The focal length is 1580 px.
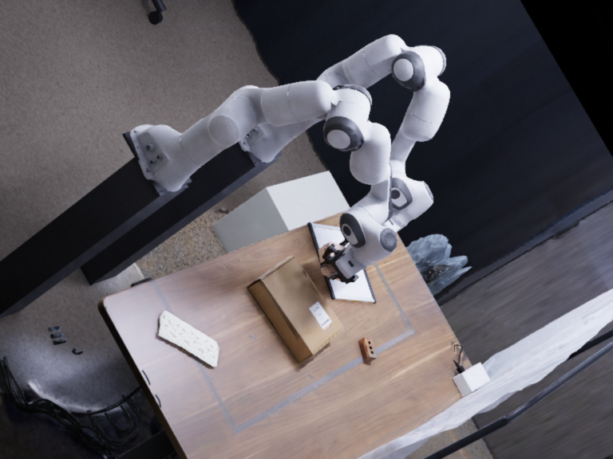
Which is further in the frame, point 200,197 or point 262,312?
point 200,197

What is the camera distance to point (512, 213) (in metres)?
6.500

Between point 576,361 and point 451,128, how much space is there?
1093 mm

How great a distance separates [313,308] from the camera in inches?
189.30

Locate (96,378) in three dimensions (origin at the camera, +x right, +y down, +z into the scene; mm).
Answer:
(-712, 504, 5364)

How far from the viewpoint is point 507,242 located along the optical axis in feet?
21.451

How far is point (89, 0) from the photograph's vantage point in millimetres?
6339

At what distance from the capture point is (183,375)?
4.353 metres

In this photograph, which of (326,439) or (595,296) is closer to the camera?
(326,439)

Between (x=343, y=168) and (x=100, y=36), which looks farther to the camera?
(x=343, y=168)

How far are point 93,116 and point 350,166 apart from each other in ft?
5.860

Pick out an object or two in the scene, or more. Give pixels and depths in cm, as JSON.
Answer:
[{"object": "white power socket box", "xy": [476, 376], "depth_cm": 530.2}, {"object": "white patterned slab", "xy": [199, 350], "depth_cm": 443.3}, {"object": "brown cardboard box", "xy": [286, 300], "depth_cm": 473.4}, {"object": "small red brick", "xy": [368, 350], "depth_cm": 497.1}]

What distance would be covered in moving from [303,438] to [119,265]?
47.35 inches

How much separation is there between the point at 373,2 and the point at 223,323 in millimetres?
2468

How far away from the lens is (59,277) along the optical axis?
16.591ft

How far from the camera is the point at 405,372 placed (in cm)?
510.9

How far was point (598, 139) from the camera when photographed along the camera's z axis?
20.436 feet

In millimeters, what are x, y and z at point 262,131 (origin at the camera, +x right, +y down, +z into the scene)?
(-138, -313, 5028)
